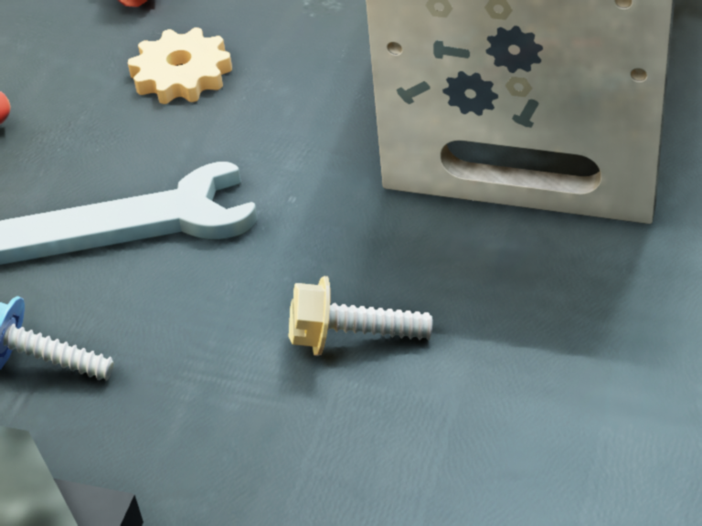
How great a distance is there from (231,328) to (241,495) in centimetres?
9.0

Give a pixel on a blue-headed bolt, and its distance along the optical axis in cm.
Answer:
[22, 341], 61.4 cm

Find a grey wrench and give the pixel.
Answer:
(27, 235)

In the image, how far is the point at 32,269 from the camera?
0.671 m

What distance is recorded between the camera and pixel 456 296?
63.8 centimetres

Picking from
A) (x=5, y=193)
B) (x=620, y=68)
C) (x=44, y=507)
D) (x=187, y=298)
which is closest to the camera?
(x=44, y=507)

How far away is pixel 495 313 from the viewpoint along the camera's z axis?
0.629m

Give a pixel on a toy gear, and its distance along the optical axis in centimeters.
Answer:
(154,65), 75.8 centimeters

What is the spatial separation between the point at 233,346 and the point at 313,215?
0.086 meters

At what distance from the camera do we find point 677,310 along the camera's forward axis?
623 mm

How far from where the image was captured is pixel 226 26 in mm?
794

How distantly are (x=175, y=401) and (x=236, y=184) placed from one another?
13.4 centimetres

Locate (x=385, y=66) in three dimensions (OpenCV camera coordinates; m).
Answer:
(0.015, -0.087, 0.637)

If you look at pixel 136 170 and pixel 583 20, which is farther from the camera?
pixel 136 170

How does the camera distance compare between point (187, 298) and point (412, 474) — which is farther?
point (187, 298)

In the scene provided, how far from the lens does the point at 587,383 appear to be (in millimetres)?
598

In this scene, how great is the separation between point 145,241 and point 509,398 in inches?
7.60

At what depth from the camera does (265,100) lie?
746 mm

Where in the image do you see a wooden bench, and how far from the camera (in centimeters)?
(456, 56), 62.2 centimeters

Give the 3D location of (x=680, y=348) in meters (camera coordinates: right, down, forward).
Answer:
(0.138, 0.036, 0.607)

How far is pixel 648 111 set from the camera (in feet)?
2.016
